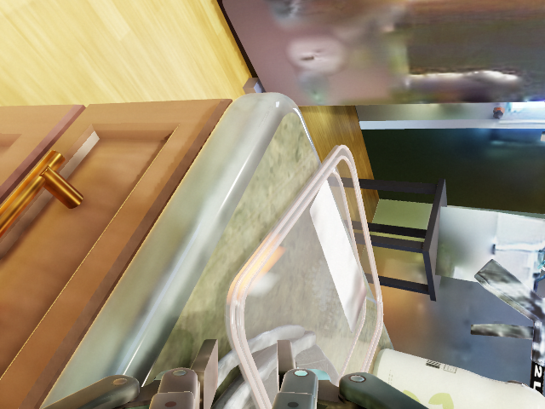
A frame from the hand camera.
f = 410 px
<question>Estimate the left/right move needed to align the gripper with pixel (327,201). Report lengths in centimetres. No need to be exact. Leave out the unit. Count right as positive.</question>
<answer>5</answer>
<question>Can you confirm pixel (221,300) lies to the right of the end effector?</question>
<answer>no</answer>
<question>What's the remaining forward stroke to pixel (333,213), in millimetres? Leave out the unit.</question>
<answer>97</answer>
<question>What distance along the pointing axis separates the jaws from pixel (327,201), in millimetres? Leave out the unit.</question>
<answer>92</answer>
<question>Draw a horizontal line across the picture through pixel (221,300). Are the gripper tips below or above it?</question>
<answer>below</answer>
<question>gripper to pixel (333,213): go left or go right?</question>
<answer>right</answer>
